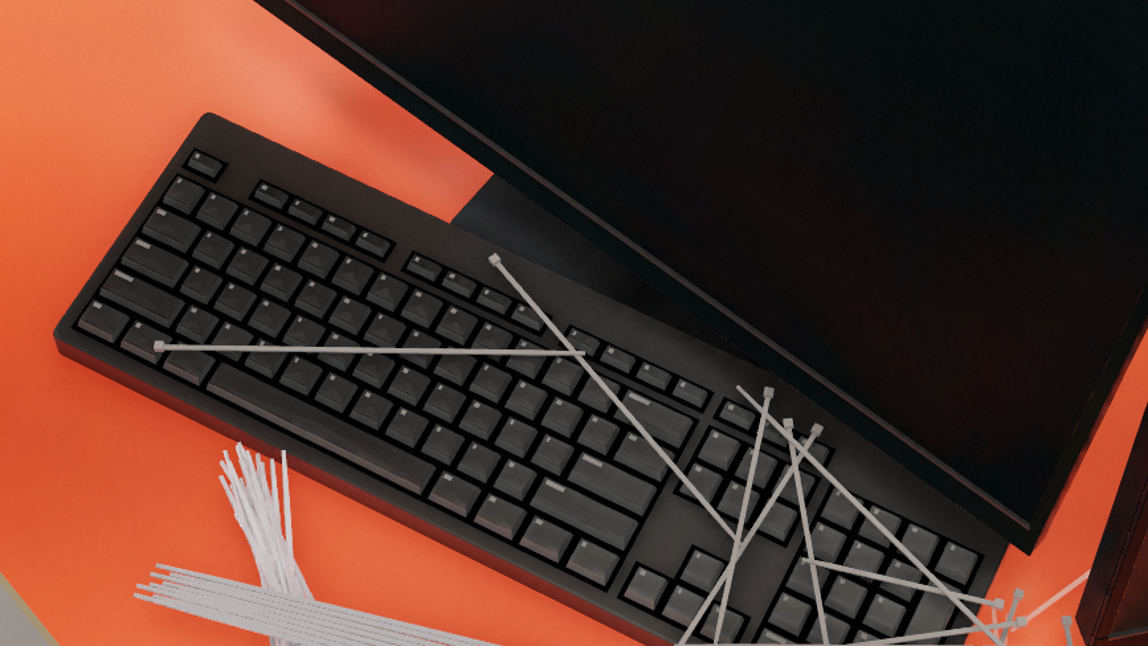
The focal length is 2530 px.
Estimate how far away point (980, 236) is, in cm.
97.0
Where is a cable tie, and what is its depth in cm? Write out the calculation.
Location: (348, 350)
Edges: (153, 346), (583, 351)
Size in pixels = √((583 − 153)² + (351 − 346)²) = 430 px
Physical size ≈ 19.4 cm
Distance from the camera = focal length × physical size / size in pixels = 2530 × 19.4 / 430 = 114.1 cm
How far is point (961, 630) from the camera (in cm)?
108.0
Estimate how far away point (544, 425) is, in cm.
113.1
